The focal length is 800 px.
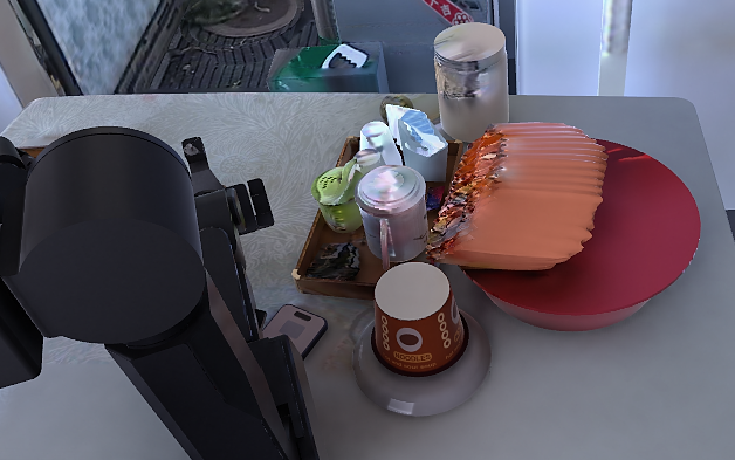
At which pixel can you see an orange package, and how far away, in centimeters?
(517, 203), 90.8 centimeters

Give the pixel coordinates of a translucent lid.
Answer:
(437,395)

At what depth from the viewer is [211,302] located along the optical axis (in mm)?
621

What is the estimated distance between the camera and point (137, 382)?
24.72 inches

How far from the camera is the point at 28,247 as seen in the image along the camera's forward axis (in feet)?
1.659

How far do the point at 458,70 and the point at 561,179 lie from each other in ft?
1.039

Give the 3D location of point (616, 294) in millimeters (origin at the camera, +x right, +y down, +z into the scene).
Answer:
(281, 73, 904)

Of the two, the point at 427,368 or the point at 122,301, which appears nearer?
the point at 122,301

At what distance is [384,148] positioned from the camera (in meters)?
1.186

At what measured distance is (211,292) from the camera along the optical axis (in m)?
0.633

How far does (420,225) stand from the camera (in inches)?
41.74

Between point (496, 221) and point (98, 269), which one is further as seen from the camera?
point (496, 221)

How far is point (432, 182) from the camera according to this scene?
1201 millimetres

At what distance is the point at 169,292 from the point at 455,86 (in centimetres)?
73.1

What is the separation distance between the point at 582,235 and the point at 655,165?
0.216m

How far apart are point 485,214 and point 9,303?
1.751 feet

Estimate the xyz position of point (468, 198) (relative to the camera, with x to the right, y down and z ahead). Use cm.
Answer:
(12.2, -3.8, 96.8)

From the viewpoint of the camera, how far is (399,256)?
3.539 feet

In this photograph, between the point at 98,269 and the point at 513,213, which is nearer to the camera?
the point at 98,269
